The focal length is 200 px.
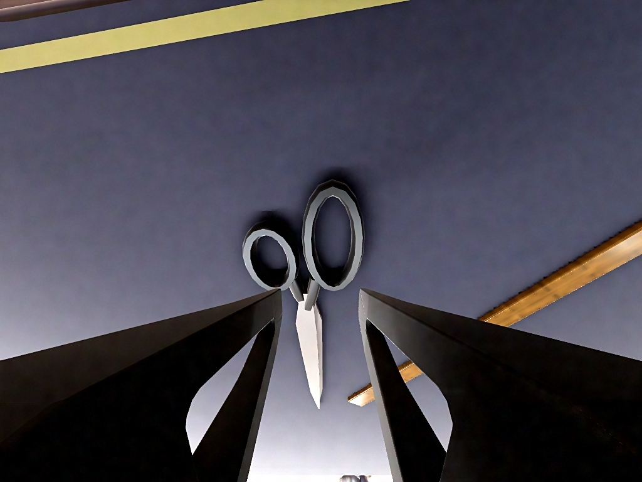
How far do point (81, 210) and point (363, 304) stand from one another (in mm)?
184

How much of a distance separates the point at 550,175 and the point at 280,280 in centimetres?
17.5

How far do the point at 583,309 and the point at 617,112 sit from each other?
156 mm

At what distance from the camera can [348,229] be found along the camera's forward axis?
13.2 centimetres

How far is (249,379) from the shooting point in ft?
0.210

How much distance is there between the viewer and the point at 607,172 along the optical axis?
0.111 meters

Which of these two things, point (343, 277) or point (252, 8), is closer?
point (252, 8)

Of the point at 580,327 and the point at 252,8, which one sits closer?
the point at 252,8

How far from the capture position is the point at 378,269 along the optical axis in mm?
149

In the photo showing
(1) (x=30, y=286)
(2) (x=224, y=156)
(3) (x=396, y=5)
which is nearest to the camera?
(3) (x=396, y=5)

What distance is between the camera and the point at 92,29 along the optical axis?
0.282 feet

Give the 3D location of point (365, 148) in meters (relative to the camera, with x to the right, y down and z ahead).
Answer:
(0.024, -0.050, 0.107)

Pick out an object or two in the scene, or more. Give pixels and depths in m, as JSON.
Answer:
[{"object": "long wooden ruler", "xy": [508, 312], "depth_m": 0.162}, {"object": "scissors", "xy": [311, 350], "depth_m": 0.190}]

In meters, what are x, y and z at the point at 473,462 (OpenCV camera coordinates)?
(0.020, 0.029, 0.027)

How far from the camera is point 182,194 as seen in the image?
123 millimetres

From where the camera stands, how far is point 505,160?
0.109 metres

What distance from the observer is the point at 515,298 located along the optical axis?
15.8 cm

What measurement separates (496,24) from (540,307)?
19.0 cm
